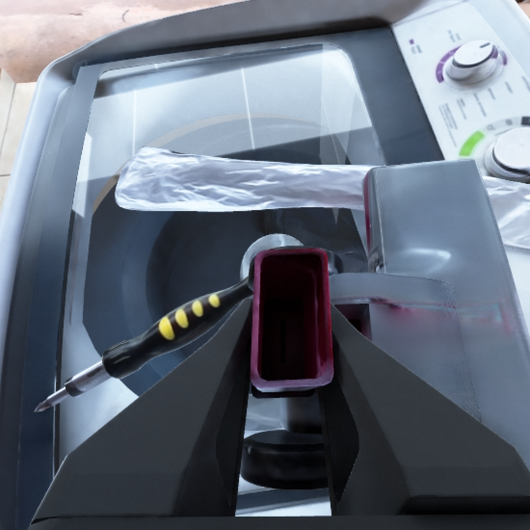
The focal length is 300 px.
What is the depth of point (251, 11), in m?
0.39
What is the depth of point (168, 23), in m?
0.39
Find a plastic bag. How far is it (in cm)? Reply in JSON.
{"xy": [259, 190], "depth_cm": 31.3}
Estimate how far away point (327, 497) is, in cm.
22.7
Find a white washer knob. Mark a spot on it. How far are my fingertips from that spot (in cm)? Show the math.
Where the fingertips would meet: at (282, 308), depth ~ 11.7 cm
White washer knob: at (529, 153), depth ~ 28.5 cm
Ahead = object depth - fingertip depth = 28.5 - 11.7 = 16.8 cm
Right of the fingertips ~ 23.5 cm
Down from the fingertips ~ -13.1 cm
Straight-line distance = sqrt(ahead**2 + right**2 + down**2) = sqrt(16.8**2 + 23.5**2 + (-13.1)**2) = 31.7 cm
